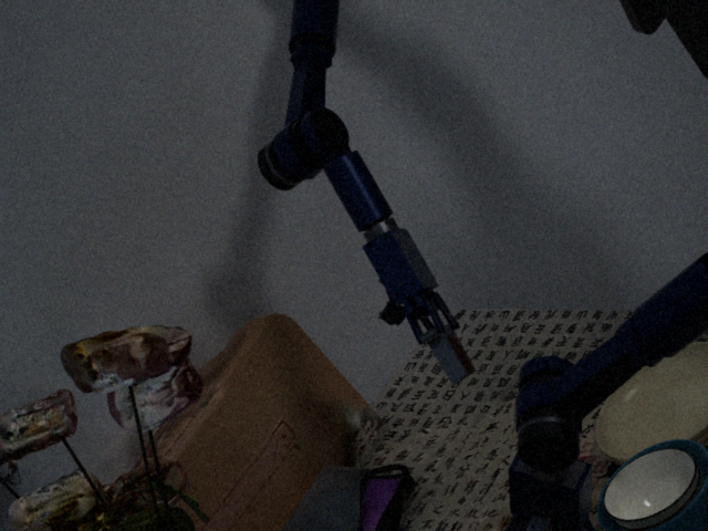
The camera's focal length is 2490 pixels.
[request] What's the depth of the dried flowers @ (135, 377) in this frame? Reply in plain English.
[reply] About 2.80 meters from the camera.
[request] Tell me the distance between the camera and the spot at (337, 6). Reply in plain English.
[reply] Close to 3.17 meters.
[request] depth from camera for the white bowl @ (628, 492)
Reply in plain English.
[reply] Its depth is about 2.87 meters.
